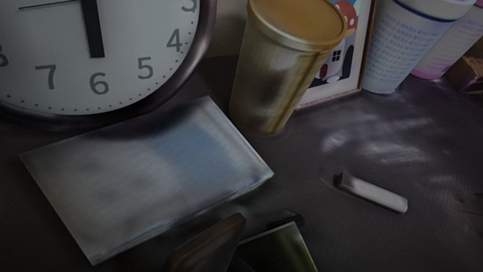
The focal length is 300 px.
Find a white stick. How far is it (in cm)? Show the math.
Location: (384, 197)
Opposite edges: (337, 178), (407, 207)
Size in pixels = sqrt((407 - 337)^2 + (207 - 178)^2) = 76 px
Real size ≈ 9.1 cm
Distance from the camera = focal length * real size / size in pixels = 300 * 9.1 / 76 = 35.9 cm
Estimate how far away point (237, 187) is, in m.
0.31
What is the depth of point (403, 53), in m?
0.44
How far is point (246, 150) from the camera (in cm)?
34.5
